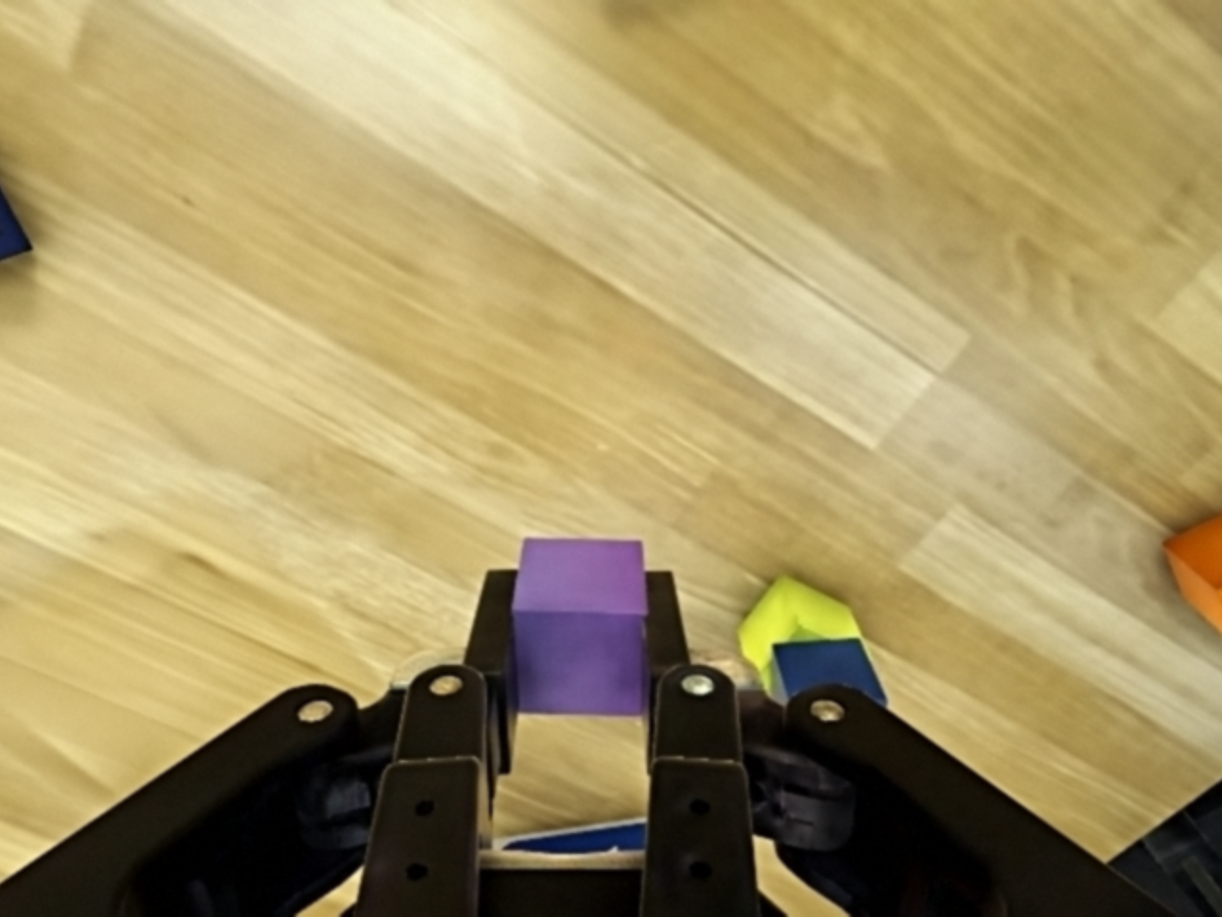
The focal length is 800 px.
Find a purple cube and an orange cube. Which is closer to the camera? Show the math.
Purple cube: pixel (573, 665), depth ≈ 15.2 cm
Orange cube: pixel (1213, 556), depth ≈ 23.1 cm
Comparison: 15.2 < 23.1
Answer: purple cube
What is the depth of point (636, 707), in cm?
15.7
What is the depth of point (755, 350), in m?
0.22
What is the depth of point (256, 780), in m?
0.10
